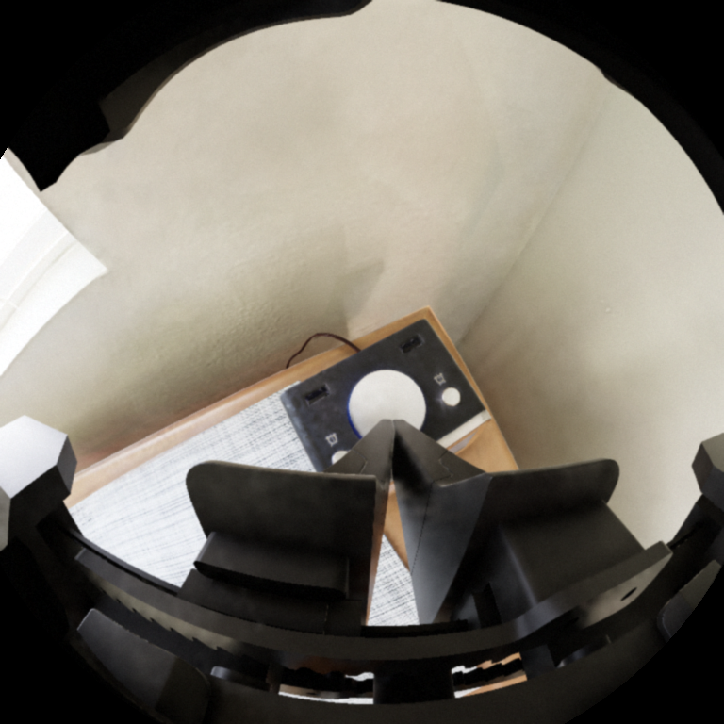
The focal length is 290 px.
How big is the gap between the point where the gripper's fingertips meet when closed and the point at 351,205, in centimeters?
17.1

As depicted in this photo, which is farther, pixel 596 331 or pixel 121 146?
pixel 596 331

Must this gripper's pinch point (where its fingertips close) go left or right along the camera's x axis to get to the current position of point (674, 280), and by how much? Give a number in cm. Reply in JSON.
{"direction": "right", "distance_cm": 31.9}

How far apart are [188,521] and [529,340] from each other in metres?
0.564

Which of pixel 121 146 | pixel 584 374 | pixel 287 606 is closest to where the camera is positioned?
pixel 287 606

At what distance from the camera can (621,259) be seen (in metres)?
0.223

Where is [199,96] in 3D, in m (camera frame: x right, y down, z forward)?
(-0.078, -0.127, 0.078)

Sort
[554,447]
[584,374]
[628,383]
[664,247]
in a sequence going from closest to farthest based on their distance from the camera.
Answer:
1. [664,247]
2. [628,383]
3. [584,374]
4. [554,447]

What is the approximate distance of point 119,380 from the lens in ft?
0.757

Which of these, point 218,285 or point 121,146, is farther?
point 218,285

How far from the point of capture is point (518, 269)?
16.46 inches

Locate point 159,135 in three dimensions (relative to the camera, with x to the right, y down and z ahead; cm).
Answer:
(-10.1, -11.3, 8.4)

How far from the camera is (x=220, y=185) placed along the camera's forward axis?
13.2 cm

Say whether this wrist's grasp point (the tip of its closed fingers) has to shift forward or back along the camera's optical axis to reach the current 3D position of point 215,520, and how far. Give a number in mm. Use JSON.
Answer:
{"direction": "back", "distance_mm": 71}

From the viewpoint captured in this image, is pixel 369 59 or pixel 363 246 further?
pixel 363 246

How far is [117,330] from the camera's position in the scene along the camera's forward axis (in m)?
0.178

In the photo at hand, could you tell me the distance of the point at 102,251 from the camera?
118 millimetres

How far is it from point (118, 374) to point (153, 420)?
16.0 cm

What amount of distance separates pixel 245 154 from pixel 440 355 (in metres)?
0.161

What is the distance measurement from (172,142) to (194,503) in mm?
162

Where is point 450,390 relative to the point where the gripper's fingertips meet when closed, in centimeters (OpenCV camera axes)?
(3.6, -1.2, 3.8)

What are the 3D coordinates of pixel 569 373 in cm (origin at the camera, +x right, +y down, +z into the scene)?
(34.7, 2.0, 39.0)

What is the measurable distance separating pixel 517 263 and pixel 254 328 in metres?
0.418

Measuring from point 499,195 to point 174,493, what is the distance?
16.54 inches

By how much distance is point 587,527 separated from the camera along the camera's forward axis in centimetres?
2.9

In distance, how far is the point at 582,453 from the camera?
1.332 ft

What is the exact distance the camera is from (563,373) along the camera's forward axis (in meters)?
0.406
